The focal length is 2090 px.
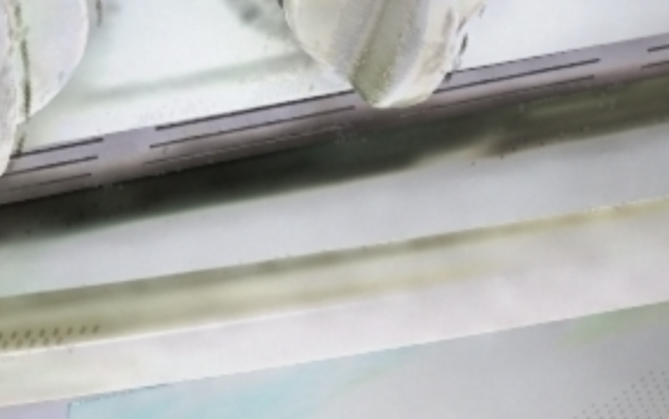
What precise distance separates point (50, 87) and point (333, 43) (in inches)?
2.39

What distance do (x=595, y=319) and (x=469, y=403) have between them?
0.062 metres

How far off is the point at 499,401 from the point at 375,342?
23.1 cm

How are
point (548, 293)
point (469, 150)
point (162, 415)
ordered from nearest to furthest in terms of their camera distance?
point (548, 293) < point (469, 150) < point (162, 415)

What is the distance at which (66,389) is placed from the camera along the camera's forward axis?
469 mm

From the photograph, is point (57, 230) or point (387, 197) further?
point (387, 197)

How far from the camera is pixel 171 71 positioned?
452 mm

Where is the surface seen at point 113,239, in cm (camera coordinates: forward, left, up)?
(51.2, 5.4, -0.8)

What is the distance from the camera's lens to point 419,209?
1.798 feet

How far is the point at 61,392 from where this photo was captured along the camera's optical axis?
47.0 cm

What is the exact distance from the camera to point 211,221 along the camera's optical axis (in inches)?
20.41

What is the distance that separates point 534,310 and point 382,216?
6.9cm

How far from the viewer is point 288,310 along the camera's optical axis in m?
0.467

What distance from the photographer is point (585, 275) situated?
48.4 cm

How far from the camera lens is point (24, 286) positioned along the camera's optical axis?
522 millimetres

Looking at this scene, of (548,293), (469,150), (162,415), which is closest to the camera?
(548,293)

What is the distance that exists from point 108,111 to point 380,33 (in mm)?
66

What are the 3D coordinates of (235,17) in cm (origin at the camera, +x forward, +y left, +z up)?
(44.6, 2.1, 4.1)

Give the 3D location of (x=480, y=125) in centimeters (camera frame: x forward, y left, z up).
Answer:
(51.3, -3.6, 2.1)

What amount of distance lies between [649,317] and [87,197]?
0.247 meters

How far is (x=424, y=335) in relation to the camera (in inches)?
19.21

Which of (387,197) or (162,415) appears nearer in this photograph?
(387,197)
